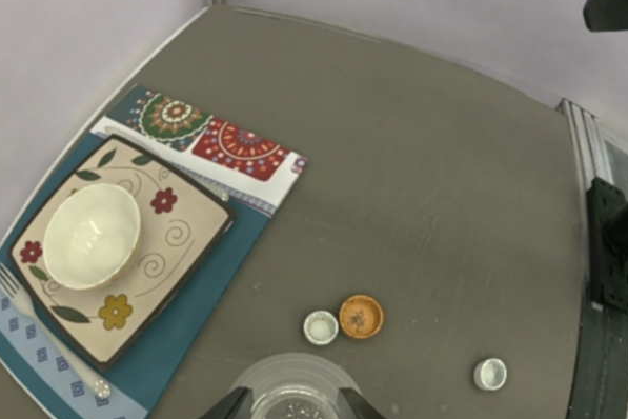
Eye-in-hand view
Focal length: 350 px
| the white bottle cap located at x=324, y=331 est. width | 3 cm |
